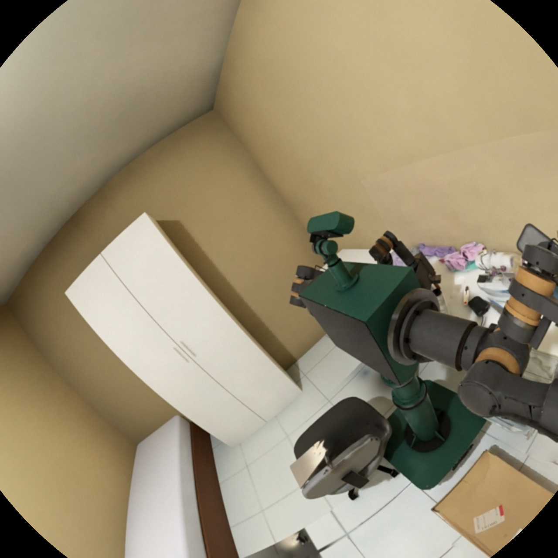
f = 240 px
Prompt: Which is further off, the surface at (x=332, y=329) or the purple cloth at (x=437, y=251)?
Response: The farther one is the purple cloth at (x=437, y=251).

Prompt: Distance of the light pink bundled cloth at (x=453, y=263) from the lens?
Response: Roughly 913 mm.

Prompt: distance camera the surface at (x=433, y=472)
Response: 678 mm, roughly.

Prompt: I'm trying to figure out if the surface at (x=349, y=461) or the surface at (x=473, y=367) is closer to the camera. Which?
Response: The surface at (x=473, y=367) is closer to the camera.

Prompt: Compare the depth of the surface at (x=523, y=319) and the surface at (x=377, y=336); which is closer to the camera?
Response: The surface at (x=523, y=319) sits closer.

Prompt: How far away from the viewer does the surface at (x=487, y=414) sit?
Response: It's 213 mm away.

